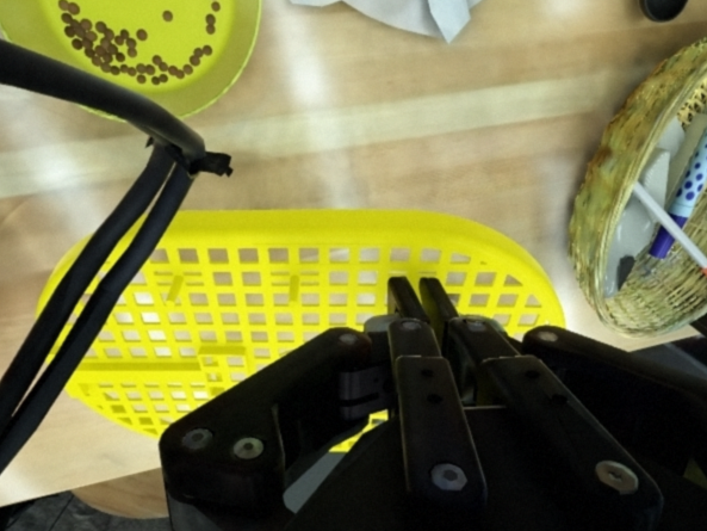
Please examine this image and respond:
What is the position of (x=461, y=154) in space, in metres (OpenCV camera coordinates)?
(0.078, -0.081, 0.340)

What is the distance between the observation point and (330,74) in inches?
11.28

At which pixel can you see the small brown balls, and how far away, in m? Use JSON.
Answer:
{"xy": [76, 42], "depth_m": 0.233}

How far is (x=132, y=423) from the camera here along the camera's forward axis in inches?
8.95

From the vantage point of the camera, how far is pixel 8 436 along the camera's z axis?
0.281ft

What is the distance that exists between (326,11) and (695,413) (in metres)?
0.263

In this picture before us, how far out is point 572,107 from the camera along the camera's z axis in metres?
0.350

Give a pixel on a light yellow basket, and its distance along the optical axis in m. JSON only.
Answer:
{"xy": [630, 149], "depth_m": 0.321}

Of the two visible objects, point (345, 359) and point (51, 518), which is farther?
point (51, 518)

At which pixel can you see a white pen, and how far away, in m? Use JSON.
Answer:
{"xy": [695, 253], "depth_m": 0.381}

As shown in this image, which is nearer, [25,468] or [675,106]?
[675,106]

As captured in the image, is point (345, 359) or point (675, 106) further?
point (675, 106)

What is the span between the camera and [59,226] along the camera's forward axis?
276 mm

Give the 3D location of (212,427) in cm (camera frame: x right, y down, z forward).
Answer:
(-2.7, 3.1, 8.6)

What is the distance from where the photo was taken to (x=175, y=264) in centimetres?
16.2

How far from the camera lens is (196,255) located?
0.313 m

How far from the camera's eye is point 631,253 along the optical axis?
39.5 cm

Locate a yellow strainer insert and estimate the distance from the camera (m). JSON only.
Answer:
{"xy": [91, 369], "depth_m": 0.192}

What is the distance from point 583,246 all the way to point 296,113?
0.772 ft

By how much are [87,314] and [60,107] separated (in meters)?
0.213

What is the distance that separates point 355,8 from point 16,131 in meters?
0.210
